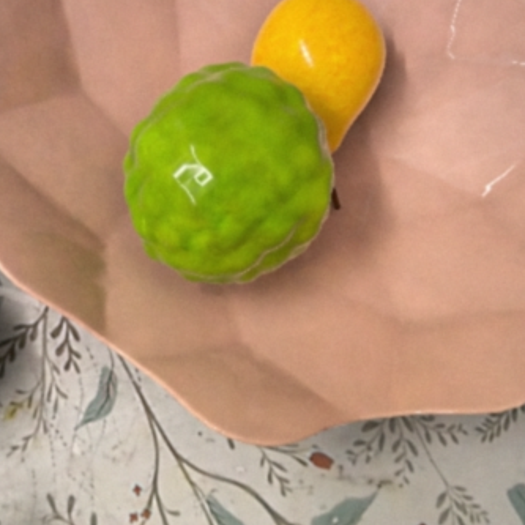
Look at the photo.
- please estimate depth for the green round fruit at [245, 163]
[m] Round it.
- 0.22 meters.
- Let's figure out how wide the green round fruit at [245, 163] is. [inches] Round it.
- 3 inches.
